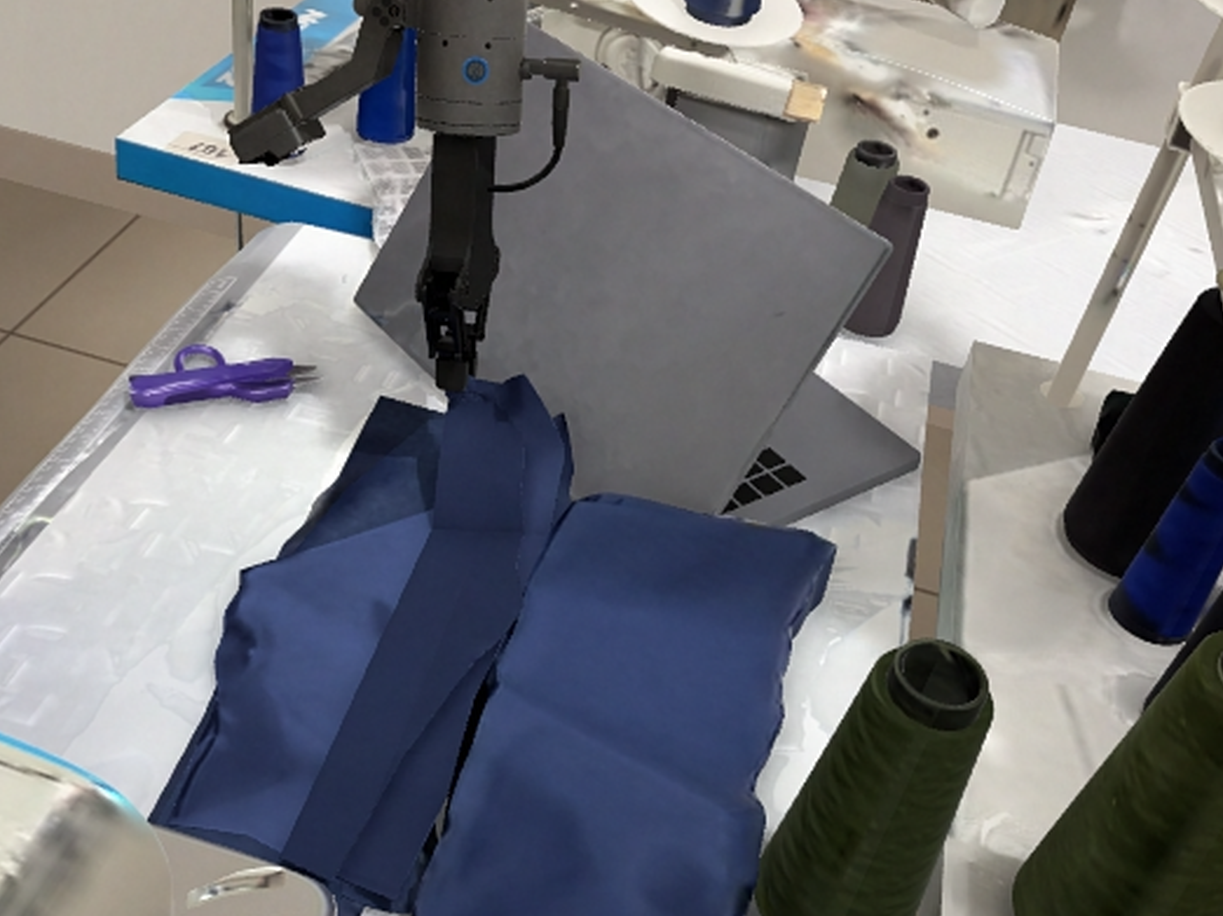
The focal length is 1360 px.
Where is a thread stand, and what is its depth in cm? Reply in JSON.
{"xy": [1212, 106], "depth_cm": 57.0}
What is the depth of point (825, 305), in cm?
71.3
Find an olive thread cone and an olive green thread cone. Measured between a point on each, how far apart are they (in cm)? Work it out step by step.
Olive thread cone: pixel (1205, 837), depth ~ 49.1 cm
Olive green thread cone: pixel (865, 809), depth ~ 53.1 cm
Difference across the image ~ 11.3 cm
Depth difference = 53.1 - 49.1 = 4.0 cm
Straight-line distance = sqrt(difference across the image**2 + depth difference**2) = sqrt(11.3**2 + 4.0**2) = 12.0 cm
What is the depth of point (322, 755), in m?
0.653
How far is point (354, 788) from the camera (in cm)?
63.4
